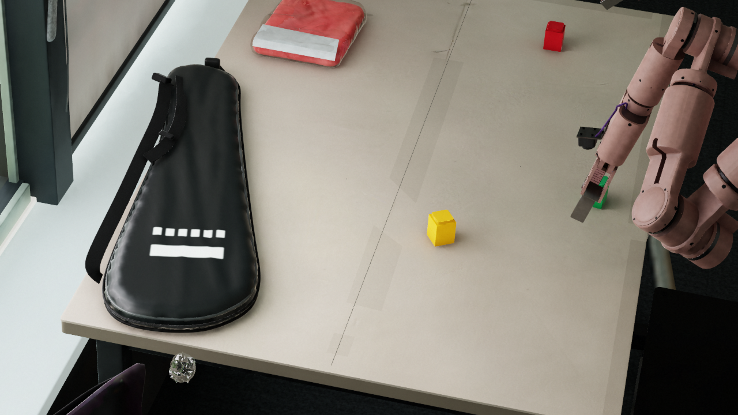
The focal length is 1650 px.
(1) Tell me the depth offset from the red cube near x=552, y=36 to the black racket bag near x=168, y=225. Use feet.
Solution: -1.7
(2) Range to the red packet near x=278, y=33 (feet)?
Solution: 9.4
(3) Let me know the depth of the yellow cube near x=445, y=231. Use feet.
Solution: 8.0
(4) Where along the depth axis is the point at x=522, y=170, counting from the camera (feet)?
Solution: 8.6
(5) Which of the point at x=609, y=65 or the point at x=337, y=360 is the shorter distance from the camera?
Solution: point at x=337, y=360
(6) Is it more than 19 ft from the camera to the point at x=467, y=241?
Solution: no
